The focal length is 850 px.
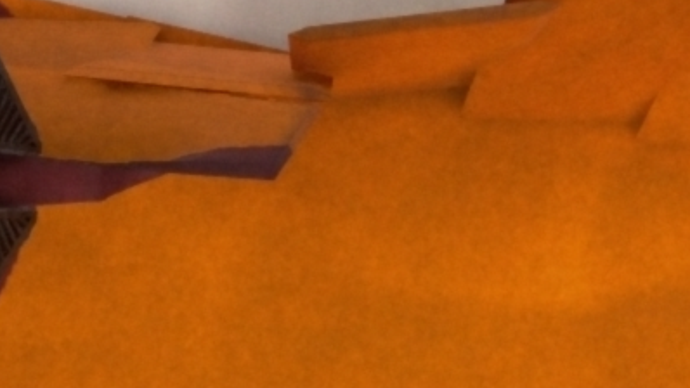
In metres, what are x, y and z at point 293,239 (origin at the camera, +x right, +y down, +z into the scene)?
(-0.020, 0.018, 0.323)

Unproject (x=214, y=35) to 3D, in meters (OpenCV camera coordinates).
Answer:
(-0.050, -0.061, 0.323)

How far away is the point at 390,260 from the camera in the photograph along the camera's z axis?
0.324 metres

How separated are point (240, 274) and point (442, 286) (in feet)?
0.254

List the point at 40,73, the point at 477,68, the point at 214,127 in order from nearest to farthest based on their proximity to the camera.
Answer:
the point at 214,127 < the point at 40,73 < the point at 477,68

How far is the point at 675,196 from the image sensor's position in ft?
1.072

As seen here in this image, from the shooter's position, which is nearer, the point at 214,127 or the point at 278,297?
the point at 214,127

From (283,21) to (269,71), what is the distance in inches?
2.40

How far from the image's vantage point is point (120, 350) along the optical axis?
320 mm

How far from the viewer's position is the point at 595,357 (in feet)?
1.071

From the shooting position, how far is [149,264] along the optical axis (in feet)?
1.053

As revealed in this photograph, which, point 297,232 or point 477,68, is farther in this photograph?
point 297,232

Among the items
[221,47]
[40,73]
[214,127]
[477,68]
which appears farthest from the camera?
[221,47]

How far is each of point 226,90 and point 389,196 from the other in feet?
0.328

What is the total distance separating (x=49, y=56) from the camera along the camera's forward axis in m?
0.279

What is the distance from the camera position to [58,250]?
1.049 ft

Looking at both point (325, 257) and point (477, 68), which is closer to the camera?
point (477, 68)

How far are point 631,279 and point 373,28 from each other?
0.491 ft

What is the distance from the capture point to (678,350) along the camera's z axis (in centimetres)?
32.7

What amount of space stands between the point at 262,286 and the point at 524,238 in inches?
3.96

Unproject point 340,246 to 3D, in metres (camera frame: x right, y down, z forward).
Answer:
(-0.002, 0.020, 0.323)

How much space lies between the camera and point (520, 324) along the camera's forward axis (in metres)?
0.326

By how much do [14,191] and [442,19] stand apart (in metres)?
0.131
